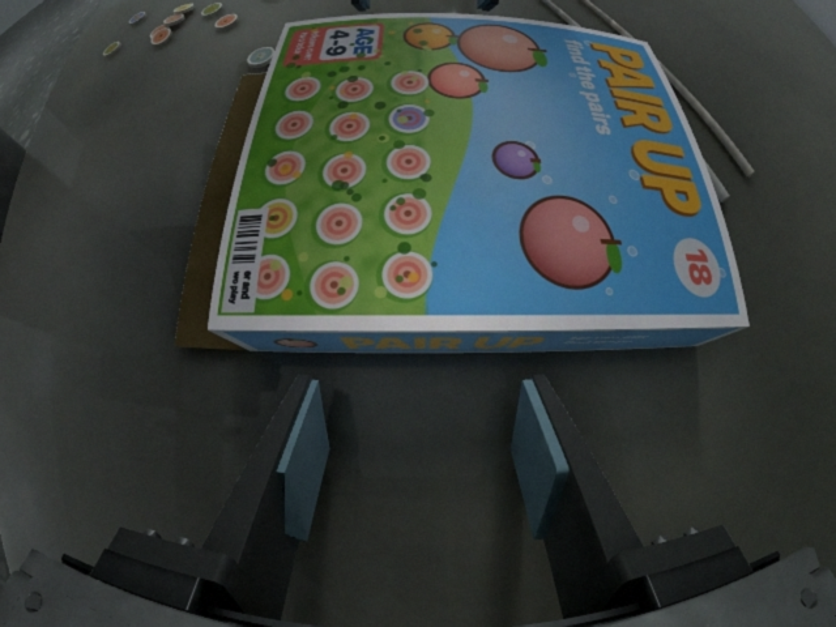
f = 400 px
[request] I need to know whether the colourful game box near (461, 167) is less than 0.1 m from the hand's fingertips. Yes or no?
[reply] yes
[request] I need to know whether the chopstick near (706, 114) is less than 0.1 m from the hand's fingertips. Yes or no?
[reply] no
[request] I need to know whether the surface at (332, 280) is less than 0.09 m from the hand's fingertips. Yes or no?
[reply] yes
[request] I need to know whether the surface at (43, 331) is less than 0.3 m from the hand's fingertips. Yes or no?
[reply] yes
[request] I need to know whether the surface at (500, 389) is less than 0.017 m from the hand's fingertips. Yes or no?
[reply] no
